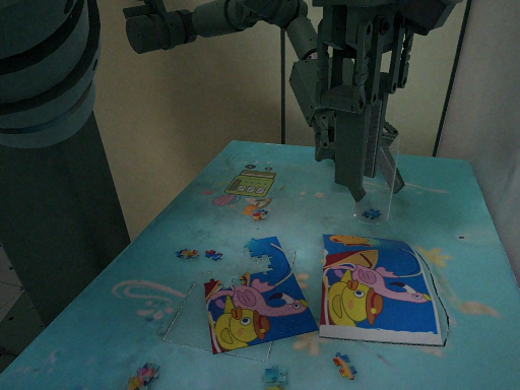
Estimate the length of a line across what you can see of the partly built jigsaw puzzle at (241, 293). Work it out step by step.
True size ≈ 10.1 cm
Edges: (206, 302), (297, 281)
Size in pixels = √((297 − 206)² + (302 − 281)²) = 93 px
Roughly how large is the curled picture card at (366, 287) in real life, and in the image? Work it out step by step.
True size ≈ 10.9 cm
Edges: (321, 285), (431, 292)
Size in pixels = √((431 − 321)² + (292 − 285)²) = 110 px
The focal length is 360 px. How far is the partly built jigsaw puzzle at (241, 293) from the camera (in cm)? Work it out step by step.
Depth = focal length × true size ÷ size in pixels = 360 × 10.1 ÷ 93 = 39.1 cm
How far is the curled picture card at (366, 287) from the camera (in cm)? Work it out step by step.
Depth = focal length × true size ÷ size in pixels = 360 × 10.9 ÷ 110 = 35.7 cm
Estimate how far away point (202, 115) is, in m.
1.135
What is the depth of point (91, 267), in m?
0.576
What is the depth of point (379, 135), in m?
0.294
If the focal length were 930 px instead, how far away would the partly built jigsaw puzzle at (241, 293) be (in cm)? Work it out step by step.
Depth = focal length × true size ÷ size in pixels = 930 × 10.1 ÷ 93 = 101.0 cm
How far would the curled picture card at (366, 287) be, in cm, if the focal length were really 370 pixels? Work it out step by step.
Depth = focal length × true size ÷ size in pixels = 370 × 10.9 ÷ 110 = 36.7 cm
